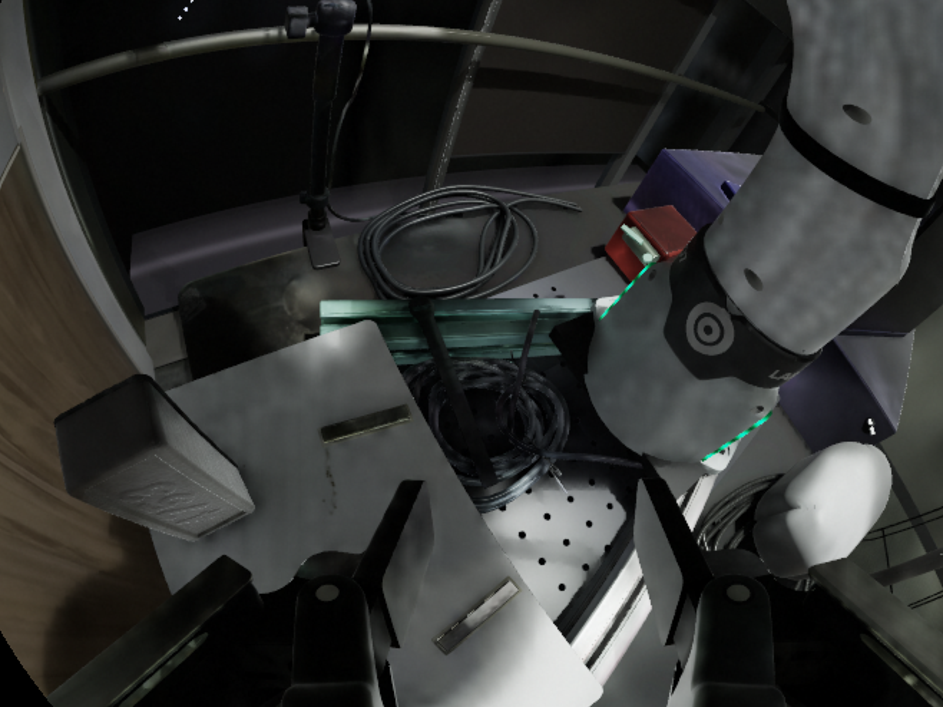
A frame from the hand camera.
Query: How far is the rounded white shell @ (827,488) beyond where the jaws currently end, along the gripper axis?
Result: 0.178 m.
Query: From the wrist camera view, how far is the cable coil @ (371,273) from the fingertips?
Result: 0.327 m.
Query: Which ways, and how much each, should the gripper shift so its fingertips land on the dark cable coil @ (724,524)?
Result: Right: 0.185 m, then down: 0.192 m, then forward: 0.216 m.
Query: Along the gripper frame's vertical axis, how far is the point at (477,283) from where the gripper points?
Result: Up: 0.026 m.
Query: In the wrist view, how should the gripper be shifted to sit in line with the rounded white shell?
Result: Right: 0.269 m, then down: 0.141 m.
